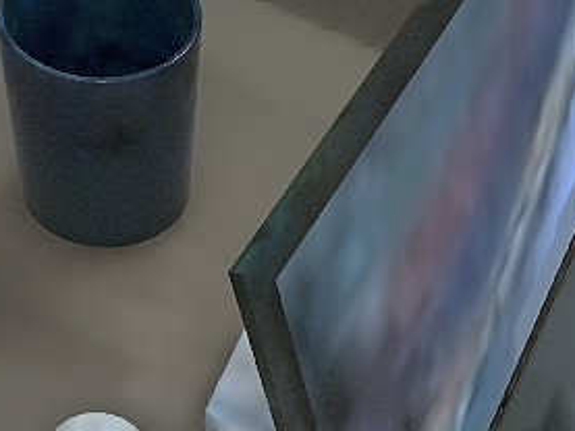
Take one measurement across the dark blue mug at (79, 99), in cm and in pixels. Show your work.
Physical size ≈ 7.7 cm
Opposite edges: (8, 99), (196, 99)
Apparent size = 196 - 8 = 188 px
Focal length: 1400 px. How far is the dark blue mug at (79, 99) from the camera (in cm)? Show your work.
Distance from the camera = focal length · physical size / apparent size = 1400 · 7.7 / 188 = 57.3 cm
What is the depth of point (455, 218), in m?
0.49
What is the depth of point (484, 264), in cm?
52.0
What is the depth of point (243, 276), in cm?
38.2
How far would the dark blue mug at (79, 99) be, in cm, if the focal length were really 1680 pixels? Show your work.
Distance from the camera = focal length · physical size / apparent size = 1680 · 7.7 / 188 = 68.8 cm
